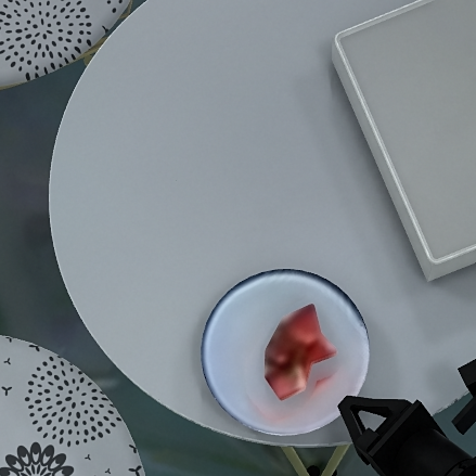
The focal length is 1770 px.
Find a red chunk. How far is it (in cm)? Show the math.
Position in the image: (295, 351)
Edges: (264, 368), (325, 337)
Span in pixels = √((325 − 264)² + (368 − 337)²) = 68 px
Actual span ≈ 6.4 cm
Distance = focal length × actual span ÷ span in pixels = 1770 × 6.4 ÷ 68 = 166.6 cm
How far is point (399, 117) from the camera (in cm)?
168.4
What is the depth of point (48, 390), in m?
1.92
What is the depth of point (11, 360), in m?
1.93
